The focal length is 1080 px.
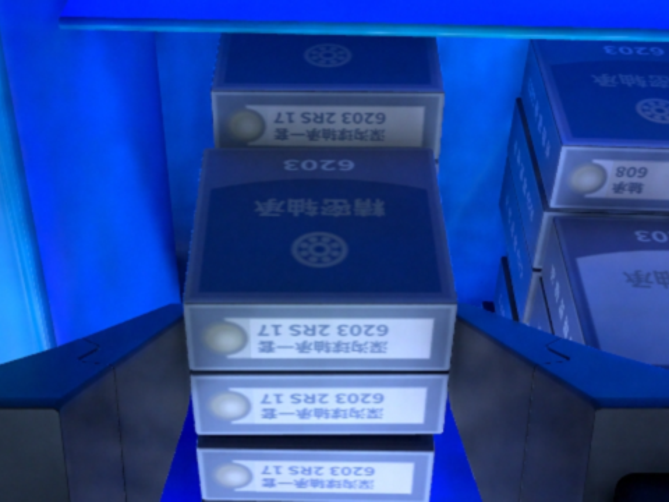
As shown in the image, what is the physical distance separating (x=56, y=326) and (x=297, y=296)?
0.043 m

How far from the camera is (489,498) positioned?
0.165m

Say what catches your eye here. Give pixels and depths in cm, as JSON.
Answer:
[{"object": "small box", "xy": [286, 239], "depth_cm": 18.8}]

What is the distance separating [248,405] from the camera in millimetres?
190

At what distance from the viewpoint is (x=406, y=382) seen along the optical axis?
18.7 cm

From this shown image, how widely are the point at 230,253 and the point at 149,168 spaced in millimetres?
75

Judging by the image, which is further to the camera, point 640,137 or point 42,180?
point 640,137

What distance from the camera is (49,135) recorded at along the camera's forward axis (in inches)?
6.81

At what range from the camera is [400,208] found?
195mm

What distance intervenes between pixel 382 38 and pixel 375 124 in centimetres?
2.2

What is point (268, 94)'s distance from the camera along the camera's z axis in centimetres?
20.6

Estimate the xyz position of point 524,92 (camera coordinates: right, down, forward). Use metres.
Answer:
(0.044, -0.037, 0.252)

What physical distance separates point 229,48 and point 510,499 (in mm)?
110

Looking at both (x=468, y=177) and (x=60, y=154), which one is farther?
(x=468, y=177)

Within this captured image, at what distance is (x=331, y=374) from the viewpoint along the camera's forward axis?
18.6 cm

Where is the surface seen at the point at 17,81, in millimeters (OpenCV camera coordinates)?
(-46, -25, 156)

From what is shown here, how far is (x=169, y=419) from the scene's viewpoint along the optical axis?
17.1 cm

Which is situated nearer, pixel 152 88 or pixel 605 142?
pixel 605 142
